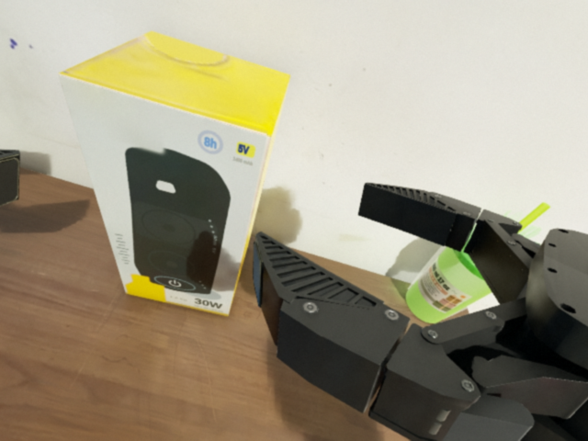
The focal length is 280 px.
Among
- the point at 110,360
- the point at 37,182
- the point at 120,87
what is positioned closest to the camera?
the point at 120,87

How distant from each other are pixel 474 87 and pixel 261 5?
22.3 centimetres

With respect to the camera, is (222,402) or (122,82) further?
(222,402)

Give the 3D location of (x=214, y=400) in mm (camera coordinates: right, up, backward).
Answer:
(-86, -193, -295)

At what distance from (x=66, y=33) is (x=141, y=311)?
0.331 metres

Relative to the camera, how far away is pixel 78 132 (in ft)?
0.622

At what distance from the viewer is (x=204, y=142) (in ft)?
0.612

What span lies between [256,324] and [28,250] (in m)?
0.313

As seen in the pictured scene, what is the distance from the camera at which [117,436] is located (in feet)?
0.835

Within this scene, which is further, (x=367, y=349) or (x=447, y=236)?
(x=447, y=236)

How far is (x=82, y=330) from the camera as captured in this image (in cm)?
30.5

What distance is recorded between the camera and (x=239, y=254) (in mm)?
268

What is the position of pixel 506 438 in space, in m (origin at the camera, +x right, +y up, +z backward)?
(0.058, -0.059, -0.077)

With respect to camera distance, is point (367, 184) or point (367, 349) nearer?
point (367, 349)

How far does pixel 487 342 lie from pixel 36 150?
1.951 feet

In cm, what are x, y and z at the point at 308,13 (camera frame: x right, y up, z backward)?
(1.3, 19.4, -25.9)

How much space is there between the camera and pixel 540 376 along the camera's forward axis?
8.4 centimetres

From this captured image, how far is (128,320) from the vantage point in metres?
0.325

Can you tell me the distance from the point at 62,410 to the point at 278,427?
21.1 centimetres

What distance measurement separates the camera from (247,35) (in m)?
0.278

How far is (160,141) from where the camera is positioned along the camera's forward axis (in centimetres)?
18.9

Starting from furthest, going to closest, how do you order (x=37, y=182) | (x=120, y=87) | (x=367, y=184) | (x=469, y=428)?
1. (x=37, y=182)
2. (x=367, y=184)
3. (x=120, y=87)
4. (x=469, y=428)

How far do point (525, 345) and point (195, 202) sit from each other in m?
0.214
